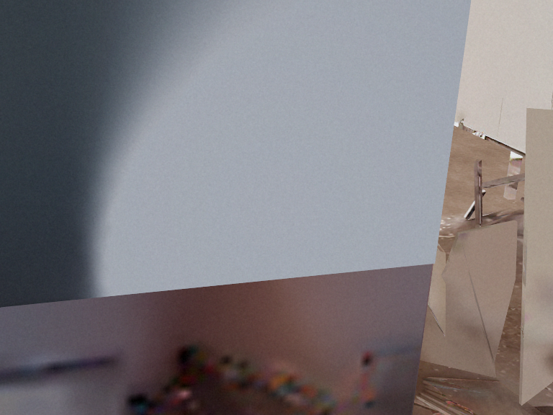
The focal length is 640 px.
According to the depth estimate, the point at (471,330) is 243 centimetres from the camera.
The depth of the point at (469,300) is 231 centimetres.
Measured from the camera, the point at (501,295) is 227 centimetres away.
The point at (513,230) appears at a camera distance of 213 centimetres.
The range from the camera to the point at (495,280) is 223 centimetres.
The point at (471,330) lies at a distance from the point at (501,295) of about 22 centimetres.
